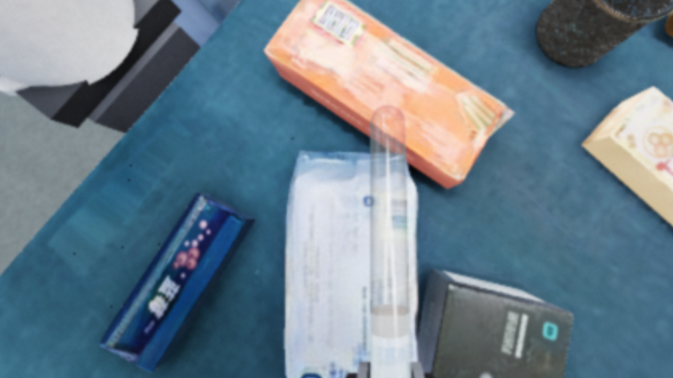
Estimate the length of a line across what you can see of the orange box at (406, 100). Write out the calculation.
Actual span ≈ 21.9 cm
Endpoints: (286, 19), (481, 150)
Apparent span = √((481 − 286)² + (150 − 19)²) = 235 px
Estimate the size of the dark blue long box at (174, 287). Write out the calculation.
Actual span ≈ 16.7 cm
Endpoints: (128, 360), (228, 203)
Apparent span = √((228 − 128)² + (360 − 203)²) = 186 px
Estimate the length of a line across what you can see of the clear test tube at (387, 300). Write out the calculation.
Actual span ≈ 1.9 cm
Endpoints: (370, 300), (408, 300)
Apparent span = 408 − 370 = 38 px
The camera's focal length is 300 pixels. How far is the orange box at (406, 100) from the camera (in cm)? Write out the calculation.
Distance from the camera = focal length × actual span / apparent span = 300 × 21.9 / 235 = 28.0 cm
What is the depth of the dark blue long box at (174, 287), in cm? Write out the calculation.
Distance from the camera = focal length × actual span / apparent span = 300 × 16.7 / 186 = 26.9 cm
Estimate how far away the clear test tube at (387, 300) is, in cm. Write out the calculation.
Distance from the camera = focal length × actual span / apparent span = 300 × 1.9 / 38 = 15.0 cm
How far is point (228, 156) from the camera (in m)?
0.316
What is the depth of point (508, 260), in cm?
30.8
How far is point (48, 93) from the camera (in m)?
0.294
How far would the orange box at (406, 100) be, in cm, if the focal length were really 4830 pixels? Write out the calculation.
Distance from the camera = focal length × actual span / apparent span = 4830 × 21.9 / 235 = 450.1 cm
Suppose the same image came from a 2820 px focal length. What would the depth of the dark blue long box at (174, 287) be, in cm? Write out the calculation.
Distance from the camera = focal length × actual span / apparent span = 2820 × 16.7 / 186 = 253.2 cm
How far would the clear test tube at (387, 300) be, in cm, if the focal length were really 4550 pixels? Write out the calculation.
Distance from the camera = focal length × actual span / apparent span = 4550 × 1.9 / 38 = 227.5 cm
